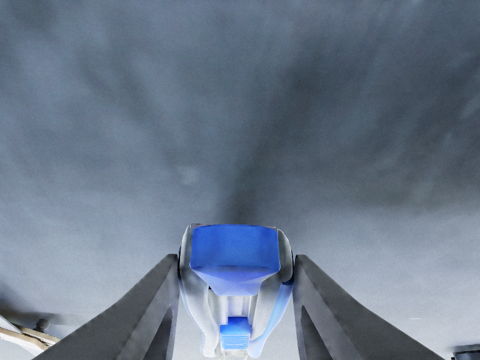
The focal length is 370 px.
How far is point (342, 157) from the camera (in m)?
0.121
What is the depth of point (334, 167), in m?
0.126
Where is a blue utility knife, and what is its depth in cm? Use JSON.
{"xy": [220, 270], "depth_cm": 9.8}
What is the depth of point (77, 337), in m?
0.063
